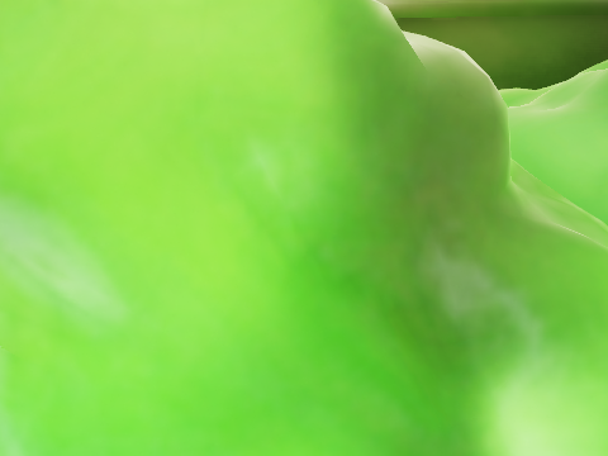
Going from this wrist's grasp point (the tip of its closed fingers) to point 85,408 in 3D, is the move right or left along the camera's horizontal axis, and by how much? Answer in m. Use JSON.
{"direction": "left", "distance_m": 0.019}

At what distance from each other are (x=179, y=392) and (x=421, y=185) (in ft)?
0.131

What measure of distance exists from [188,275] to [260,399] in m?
0.016

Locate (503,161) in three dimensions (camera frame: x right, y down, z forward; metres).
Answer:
(0.026, -0.009, 0.131)

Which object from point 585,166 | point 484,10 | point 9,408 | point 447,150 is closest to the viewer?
point 9,408

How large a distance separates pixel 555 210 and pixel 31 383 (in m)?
0.076

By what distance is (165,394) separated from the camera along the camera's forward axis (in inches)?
4.15

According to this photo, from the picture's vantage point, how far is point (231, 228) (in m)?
0.110

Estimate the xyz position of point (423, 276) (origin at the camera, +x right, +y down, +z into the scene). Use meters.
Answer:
(0.015, 0.006, 0.127)

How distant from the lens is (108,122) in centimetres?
10.3

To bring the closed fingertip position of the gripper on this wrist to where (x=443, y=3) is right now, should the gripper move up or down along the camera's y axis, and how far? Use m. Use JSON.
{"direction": "up", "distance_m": 0.035}

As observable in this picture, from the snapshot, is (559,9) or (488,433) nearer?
(488,433)

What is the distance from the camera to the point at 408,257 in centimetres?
12.5

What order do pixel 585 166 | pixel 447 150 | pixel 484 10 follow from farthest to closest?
pixel 484 10 > pixel 585 166 > pixel 447 150

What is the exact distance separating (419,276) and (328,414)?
25 mm

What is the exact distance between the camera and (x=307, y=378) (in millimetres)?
110

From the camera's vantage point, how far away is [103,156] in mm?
103

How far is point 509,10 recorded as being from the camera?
0.211 m

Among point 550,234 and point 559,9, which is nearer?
point 550,234

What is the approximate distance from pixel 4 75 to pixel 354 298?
4.8 cm

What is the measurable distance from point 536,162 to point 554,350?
41 millimetres

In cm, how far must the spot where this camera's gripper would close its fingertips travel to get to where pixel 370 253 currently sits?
2.9

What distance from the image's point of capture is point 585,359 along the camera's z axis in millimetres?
120

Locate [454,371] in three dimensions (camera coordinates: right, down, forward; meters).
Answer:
(0.019, 0.019, 0.127)

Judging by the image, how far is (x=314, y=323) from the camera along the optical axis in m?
0.113

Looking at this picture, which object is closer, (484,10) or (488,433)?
(488,433)

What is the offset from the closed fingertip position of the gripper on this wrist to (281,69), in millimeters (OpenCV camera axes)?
(2, -5, 7)
